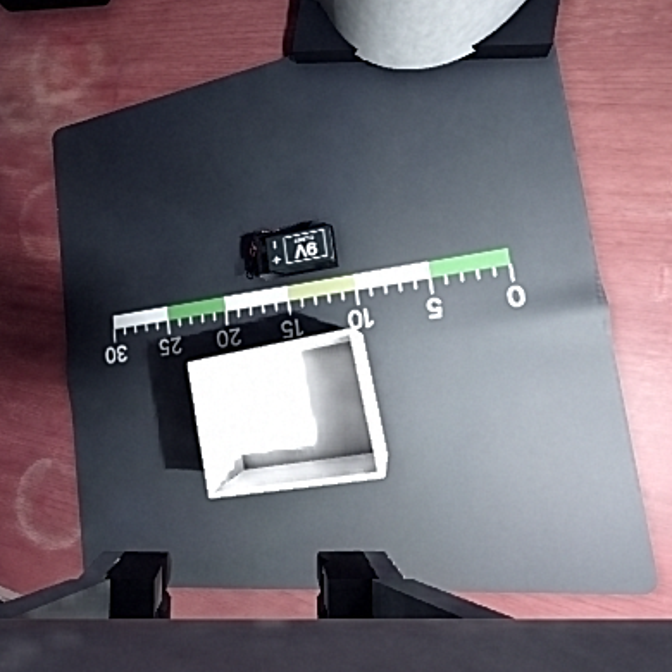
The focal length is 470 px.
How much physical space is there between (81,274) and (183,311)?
103 mm

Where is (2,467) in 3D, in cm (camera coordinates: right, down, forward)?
(-29.9, 11.7, 37.0)

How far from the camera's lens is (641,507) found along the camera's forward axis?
31.4 cm

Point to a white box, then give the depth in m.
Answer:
(323, 404), 0.337 m

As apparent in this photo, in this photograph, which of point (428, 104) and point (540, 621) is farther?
point (428, 104)

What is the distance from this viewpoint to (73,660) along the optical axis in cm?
4.2

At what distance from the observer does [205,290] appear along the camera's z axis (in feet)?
1.16

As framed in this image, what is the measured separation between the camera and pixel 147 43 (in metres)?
0.38

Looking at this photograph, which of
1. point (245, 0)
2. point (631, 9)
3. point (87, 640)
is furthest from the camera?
point (245, 0)

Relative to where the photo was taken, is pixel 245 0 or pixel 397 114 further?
pixel 245 0

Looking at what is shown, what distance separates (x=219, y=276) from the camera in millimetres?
354

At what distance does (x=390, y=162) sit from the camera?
344mm

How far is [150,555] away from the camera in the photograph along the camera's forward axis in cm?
9.3

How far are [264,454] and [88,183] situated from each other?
0.27 metres

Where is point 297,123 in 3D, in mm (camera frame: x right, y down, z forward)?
(-35, -162, 354)

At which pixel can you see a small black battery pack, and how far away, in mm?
[292, 248], 329 mm

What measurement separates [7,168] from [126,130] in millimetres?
129

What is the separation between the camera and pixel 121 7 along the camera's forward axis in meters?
0.38

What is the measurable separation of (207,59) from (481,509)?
15.52 inches
